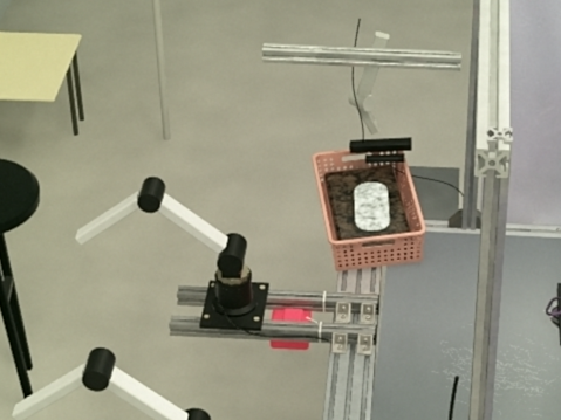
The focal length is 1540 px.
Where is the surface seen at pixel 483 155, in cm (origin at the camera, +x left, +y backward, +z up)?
(-23.8, -180.8, 6.5)

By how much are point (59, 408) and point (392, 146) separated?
4.049 ft

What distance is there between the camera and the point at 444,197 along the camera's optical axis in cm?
344.5

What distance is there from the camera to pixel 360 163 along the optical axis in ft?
11.399

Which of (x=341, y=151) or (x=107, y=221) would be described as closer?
(x=107, y=221)

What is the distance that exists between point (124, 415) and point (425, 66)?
4.569 feet

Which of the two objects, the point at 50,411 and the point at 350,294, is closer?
the point at 350,294

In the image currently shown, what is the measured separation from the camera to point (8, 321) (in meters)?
3.854

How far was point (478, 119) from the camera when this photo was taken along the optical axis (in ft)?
6.082

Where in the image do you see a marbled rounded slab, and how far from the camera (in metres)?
[377, 219], 3.285 metres

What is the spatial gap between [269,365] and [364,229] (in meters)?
0.980

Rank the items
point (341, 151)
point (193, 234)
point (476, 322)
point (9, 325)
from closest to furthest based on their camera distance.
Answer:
point (476, 322) < point (193, 234) < point (341, 151) < point (9, 325)

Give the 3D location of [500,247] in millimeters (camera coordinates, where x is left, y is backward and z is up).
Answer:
(-272, -1897, -46)

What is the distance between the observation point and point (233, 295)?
3.042m

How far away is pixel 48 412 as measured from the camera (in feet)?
13.178

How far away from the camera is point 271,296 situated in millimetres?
3131

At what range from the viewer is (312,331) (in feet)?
9.971

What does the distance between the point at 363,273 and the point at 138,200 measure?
55.5 centimetres
